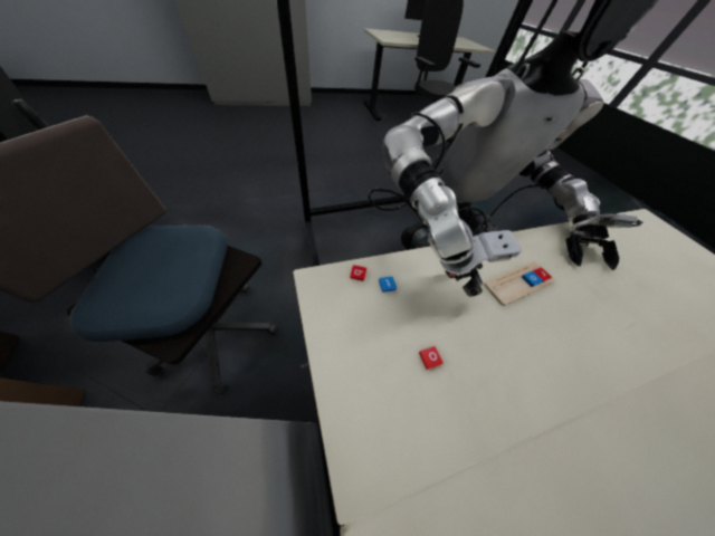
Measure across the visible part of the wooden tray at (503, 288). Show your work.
Actual span ~ 6.7 cm
Edge pixels: (513, 270), (525, 295)
Span in pixels = sqrt((525 - 513)**2 + (295 - 270)**2) = 28 px
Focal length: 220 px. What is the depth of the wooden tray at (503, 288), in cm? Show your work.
Depth = focal length * actual span / span in pixels = 220 * 6.7 / 28 = 52.6 cm
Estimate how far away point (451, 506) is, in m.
0.289
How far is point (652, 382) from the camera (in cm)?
41.1
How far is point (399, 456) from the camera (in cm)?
31.4
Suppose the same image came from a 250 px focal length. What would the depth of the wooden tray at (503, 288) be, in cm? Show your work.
Depth = focal length * actual span / span in pixels = 250 * 6.7 / 28 = 59.8 cm
